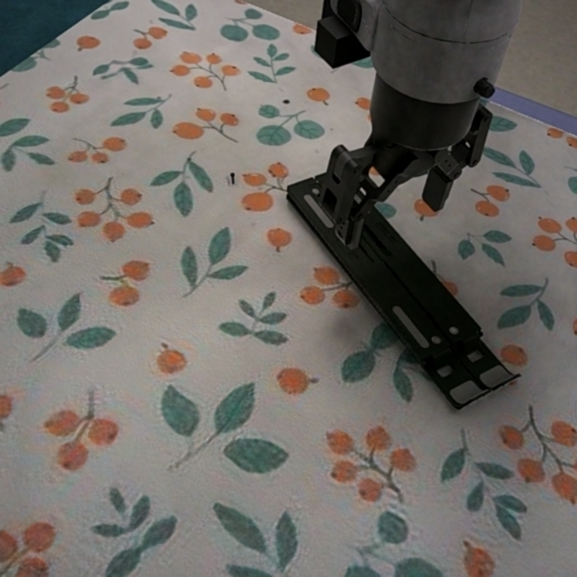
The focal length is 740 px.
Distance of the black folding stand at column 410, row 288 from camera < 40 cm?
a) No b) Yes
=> a) No
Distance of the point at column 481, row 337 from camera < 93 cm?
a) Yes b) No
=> a) Yes
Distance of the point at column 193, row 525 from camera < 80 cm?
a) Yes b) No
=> a) Yes
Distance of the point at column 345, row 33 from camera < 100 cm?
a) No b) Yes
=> b) Yes
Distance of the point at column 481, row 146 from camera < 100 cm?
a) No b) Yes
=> b) Yes
